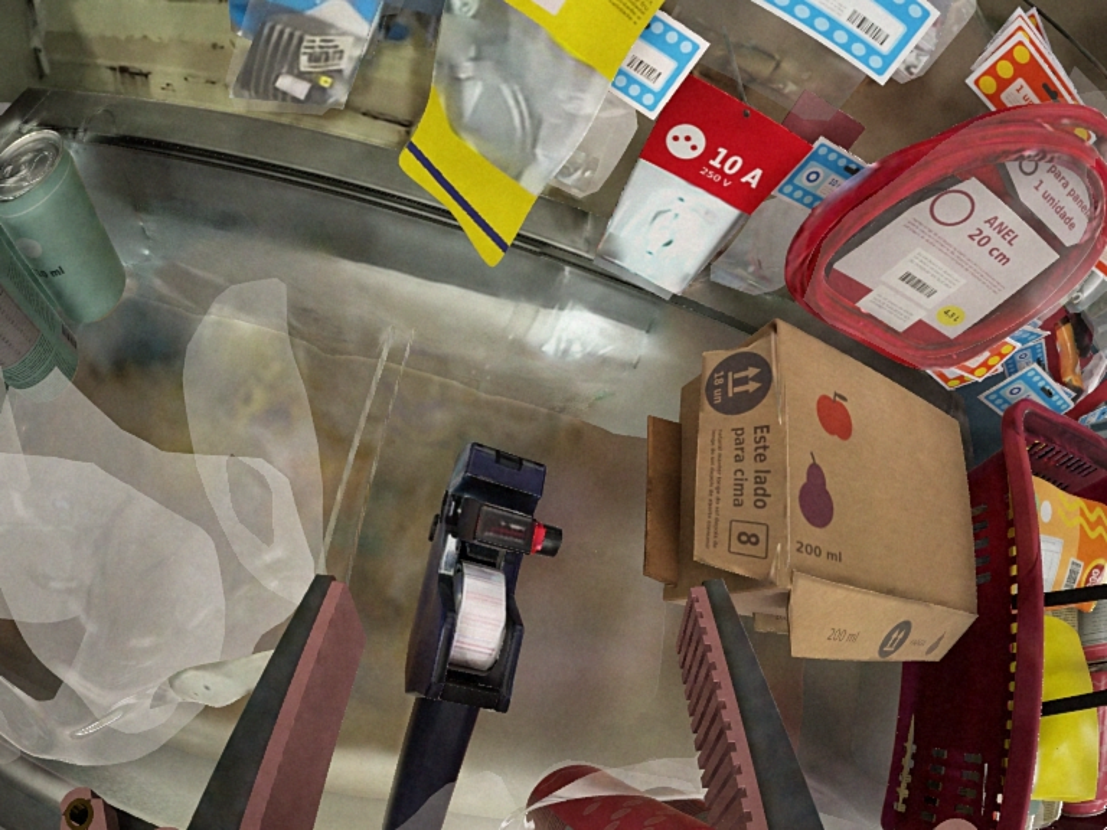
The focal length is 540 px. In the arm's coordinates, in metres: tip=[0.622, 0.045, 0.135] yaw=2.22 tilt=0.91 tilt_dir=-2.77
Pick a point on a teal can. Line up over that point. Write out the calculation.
Teal can: pixel (84, 271)
Where the gripper would land: (427, 602)
Gap right in the picture ≈ -0.244 m
Gap up in the picture ≈ 0.164 m
Picture right, in the arm's axes = (cos(yaw), sin(yaw)) = (cos(2.22), sin(2.22)) = (-0.605, 0.797)
Picture up, in the arm's axes = (-sin(yaw), cos(yaw)) = (-0.797, -0.605)
Move = gap right * picture right + gap up * picture up = -0.244 * (-0.605, 0.797) + 0.164 * (-0.797, -0.605) = (0.017, -0.294) m
New position = tip + move = (0.622, 0.045) + (0.017, -0.294) = (0.639, -0.249) m
Length of the move = sqrt(0.017^2 + (-0.294)^2) = 0.294 m
Lined up before moving (within 0.02 m)? 0.294 >= 0.02, so no
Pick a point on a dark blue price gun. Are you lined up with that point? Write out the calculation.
Dark blue price gun: pixel (447, 644)
Where the gripper would land: (427, 602)
Gap right in the picture ≈ 0.003 m
Gap up in the picture ≈ -0.019 m
Picture right, in the arm's axes = (cos(yaw), sin(yaw)) = (cos(2.22), sin(2.22)) = (-0.605, 0.797)
Picture up, in the arm's axes = (-sin(yaw), cos(yaw)) = (-0.797, -0.605)
Move = gap right * picture right + gap up * picture up = 0.003 * (-0.605, 0.797) + (-0.019) * (-0.797, -0.605) = (0.013, 0.014) m
New position = tip + move = (0.622, 0.045) + (0.013, 0.014) = (0.635, 0.059) m
Length of the move = sqrt(0.013^2 + 0.014^2) = 0.019 m
Lined up (within 0.02 m)? 0.019 < 0.02, so yes
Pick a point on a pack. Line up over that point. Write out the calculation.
Pack: pixel (692, 175)
Where the gripper would land: (427, 602)
Gap right in the picture ≈ 0.127 m
Gap up in the picture ≈ 0.247 m
Picture right, in the arm's axes = (cos(yaw), sin(yaw)) = (cos(2.22), sin(2.22)) = (-0.605, 0.797)
Picture up, in the arm's axes = (-sin(yaw), cos(yaw)) = (-0.797, -0.605)
Move = gap right * picture right + gap up * picture up = 0.127 * (-0.605, 0.797) + 0.247 * (-0.797, -0.605) = (-0.274, -0.048) m
New position = tip + move = (0.622, 0.045) + (-0.274, -0.048) = (0.348, -0.003) m
Length of the move = sqrt((-0.274)^2 + (-0.048)^2) = 0.278 m
Lined up before moving (within 0.02 m)? 0.278 >= 0.02, so no
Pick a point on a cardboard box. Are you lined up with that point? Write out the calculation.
Cardboard box: pixel (828, 503)
Where the gripper would land: (427, 602)
Gap right in the picture ≈ 0.216 m
Gap up in the picture ≈ 0.051 m
Picture right, in the arm's axes = (cos(yaw), sin(yaw)) = (cos(2.22), sin(2.22)) = (-0.605, 0.797)
Picture up, in the arm's axes = (-sin(yaw), cos(yaw)) = (-0.797, -0.605)
Move = gap right * picture right + gap up * picture up = 0.216 * (-0.605, 0.797) + 0.051 * (-0.797, -0.605) = (-0.171, 0.141) m
New position = tip + move = (0.622, 0.045) + (-0.171, 0.141) = (0.451, 0.186) m
Length of the move = sqrt((-0.171)^2 + 0.141^2) = 0.222 m
Lined up (within 0.02 m)? 0.222 >= 0.02, so no
